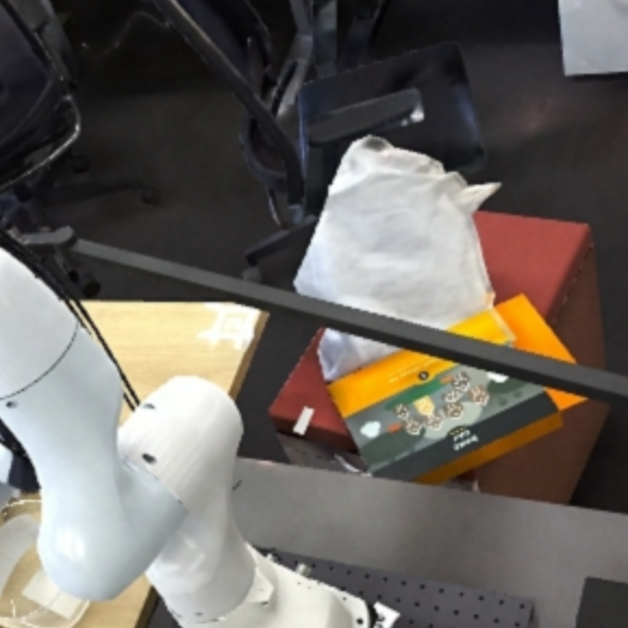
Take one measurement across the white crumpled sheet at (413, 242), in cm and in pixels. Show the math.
Real size ≈ 29.2 cm
Edge pixels: (324, 209), (486, 270)
Size in pixels = √((486 − 324)² + (270 − 209)²) = 173 px
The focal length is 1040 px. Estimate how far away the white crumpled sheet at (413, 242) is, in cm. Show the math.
Distance from the camera = focal length × real size ÷ size in pixels = 1040 × 29.2 ÷ 173 = 175.5 cm
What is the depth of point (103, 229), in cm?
328.3
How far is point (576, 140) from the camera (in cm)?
284.9
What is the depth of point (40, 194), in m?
3.20
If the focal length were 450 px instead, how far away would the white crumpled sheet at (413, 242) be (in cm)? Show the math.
Distance from the camera = focal length × real size ÷ size in pixels = 450 × 29.2 ÷ 173 = 76.0 cm
